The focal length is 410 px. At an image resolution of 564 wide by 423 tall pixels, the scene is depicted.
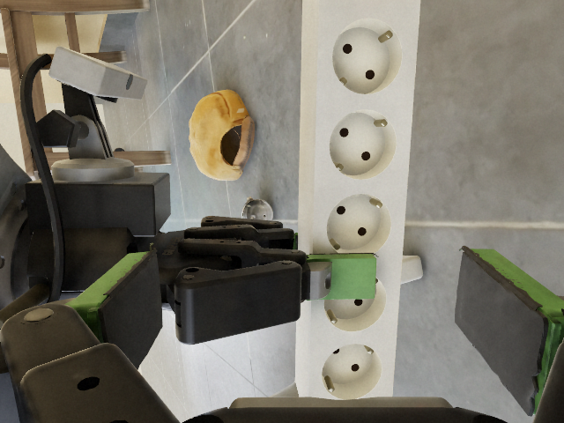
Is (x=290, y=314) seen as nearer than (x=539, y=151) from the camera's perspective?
Yes

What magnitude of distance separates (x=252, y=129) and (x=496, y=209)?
1.662ft

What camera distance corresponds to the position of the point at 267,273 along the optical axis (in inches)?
7.13

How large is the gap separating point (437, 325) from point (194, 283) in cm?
37.8

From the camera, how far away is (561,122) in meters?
0.324

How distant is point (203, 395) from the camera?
1422 millimetres

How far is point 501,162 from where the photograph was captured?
0.371 metres

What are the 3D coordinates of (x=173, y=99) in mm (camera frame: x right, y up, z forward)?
(-337, 348, 1257)

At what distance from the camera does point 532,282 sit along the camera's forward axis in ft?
0.301

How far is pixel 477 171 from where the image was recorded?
0.393 meters

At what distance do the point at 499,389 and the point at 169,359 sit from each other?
1712mm

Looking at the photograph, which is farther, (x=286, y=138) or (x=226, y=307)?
(x=286, y=138)

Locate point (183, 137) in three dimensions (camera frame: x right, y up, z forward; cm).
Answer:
(-29.4, 22.0, 121.5)

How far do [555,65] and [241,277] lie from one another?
312 mm

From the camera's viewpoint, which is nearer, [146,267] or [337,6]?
[146,267]

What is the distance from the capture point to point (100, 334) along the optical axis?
7.8cm

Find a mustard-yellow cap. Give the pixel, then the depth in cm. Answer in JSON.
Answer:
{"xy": [218, 111], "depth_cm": 81.5}

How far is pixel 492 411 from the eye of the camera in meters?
0.415
